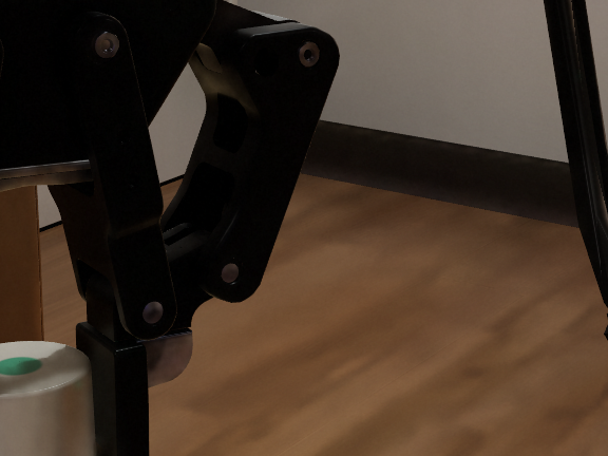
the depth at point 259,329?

2.19 m

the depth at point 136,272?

0.32 m

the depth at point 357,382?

2.02 m

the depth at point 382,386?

2.01 m

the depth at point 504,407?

1.96 m

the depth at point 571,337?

2.18 m

